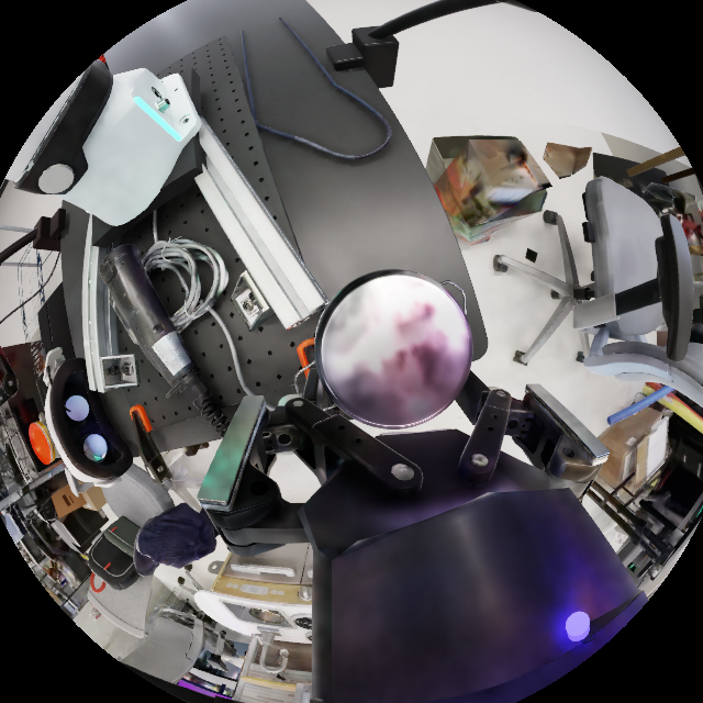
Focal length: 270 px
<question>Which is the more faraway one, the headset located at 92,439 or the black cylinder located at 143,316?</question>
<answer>The headset.</answer>
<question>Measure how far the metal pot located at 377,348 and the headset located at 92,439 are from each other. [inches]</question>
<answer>Somewhere around 17.5 inches.</answer>
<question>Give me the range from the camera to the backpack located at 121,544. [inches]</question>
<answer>Looks like 21.1 inches.</answer>
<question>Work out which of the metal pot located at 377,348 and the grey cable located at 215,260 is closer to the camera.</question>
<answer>The metal pot is nearer.</answer>
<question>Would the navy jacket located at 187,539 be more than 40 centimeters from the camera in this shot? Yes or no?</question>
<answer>Yes.</answer>
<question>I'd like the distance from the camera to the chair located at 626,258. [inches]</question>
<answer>Estimated at 16.6 inches.</answer>
